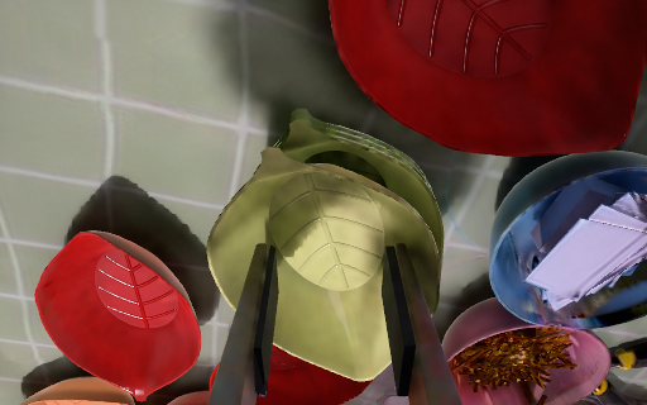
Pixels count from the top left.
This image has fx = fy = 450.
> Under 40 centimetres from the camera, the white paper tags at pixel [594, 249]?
yep
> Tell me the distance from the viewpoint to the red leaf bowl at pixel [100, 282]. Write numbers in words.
twenty-two centimetres
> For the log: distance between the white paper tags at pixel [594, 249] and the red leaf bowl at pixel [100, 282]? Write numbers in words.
twenty-two centimetres
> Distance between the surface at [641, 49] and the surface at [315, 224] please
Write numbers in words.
eleven centimetres
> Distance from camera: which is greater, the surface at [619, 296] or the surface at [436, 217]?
the surface at [619, 296]
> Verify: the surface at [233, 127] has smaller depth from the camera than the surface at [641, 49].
nope
